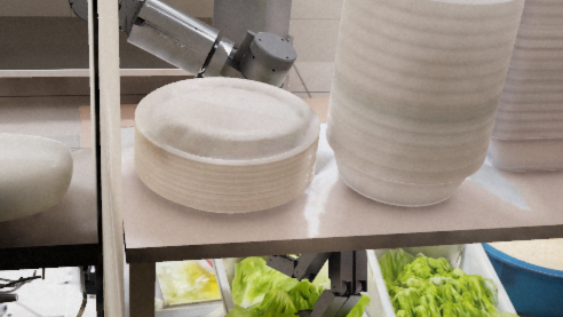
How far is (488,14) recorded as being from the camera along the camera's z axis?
2.616 feet

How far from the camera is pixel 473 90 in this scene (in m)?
0.840

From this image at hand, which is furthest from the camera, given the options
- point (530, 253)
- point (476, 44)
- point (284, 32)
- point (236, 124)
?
point (284, 32)

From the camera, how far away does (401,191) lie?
2.950ft

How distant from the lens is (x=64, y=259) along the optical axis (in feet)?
3.271

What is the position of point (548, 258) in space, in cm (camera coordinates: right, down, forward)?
(41.7, 15.5, 136.2)

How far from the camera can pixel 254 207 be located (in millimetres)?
865

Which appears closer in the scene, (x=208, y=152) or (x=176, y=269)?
(x=208, y=152)

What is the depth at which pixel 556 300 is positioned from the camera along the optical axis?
52.40 inches

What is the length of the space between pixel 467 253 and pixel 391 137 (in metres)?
0.529

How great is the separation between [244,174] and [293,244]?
0.092 meters

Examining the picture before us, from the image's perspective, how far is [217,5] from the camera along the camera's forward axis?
174.6 centimetres

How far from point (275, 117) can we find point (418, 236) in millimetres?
196

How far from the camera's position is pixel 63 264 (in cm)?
100.1

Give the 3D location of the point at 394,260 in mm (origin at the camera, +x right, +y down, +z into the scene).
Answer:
(171, 154, 1323)

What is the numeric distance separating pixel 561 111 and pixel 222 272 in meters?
0.502

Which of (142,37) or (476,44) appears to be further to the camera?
(142,37)

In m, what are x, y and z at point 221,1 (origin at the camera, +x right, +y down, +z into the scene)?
(-0.119, -0.310, 1.738)

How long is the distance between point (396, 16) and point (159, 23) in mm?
479

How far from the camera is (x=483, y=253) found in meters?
1.293

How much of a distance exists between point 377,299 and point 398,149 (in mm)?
457

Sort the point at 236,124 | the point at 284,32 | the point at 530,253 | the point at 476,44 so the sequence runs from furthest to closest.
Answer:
the point at 284,32
the point at 530,253
the point at 236,124
the point at 476,44

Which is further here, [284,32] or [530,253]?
[284,32]
